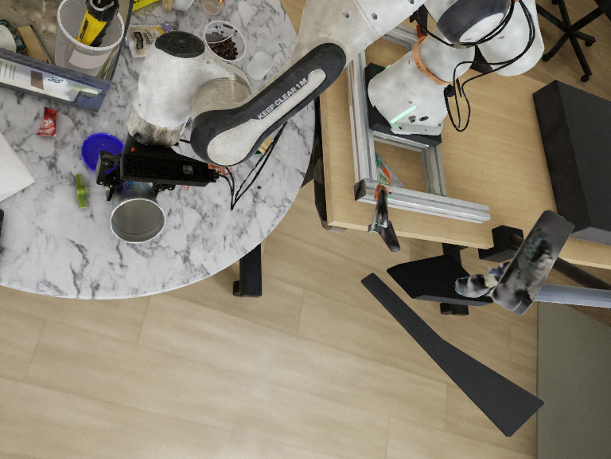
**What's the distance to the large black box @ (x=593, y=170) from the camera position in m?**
approx. 1.74 metres

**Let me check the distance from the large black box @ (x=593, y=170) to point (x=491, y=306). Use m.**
approx. 1.03 metres

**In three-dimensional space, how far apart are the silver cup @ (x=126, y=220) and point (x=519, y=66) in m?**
approx. 0.79 metres

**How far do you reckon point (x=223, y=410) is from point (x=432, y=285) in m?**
approx. 0.80 metres

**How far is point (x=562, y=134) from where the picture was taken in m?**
approx. 1.75 metres

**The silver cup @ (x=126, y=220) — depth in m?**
approx. 1.06 metres

